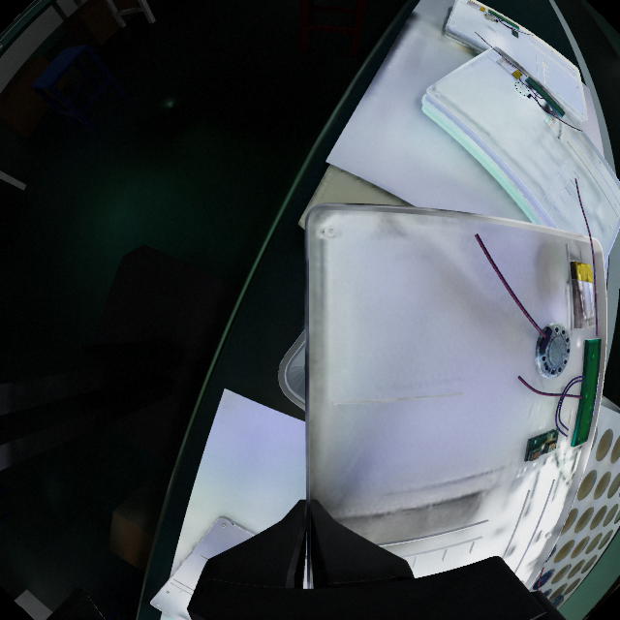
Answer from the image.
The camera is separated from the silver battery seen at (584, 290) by 4 in.
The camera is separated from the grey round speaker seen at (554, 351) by 4 in.
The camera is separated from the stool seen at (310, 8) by 37 in.
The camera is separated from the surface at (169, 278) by 30 in.
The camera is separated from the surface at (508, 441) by 4 in.
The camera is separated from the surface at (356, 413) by 4 in.
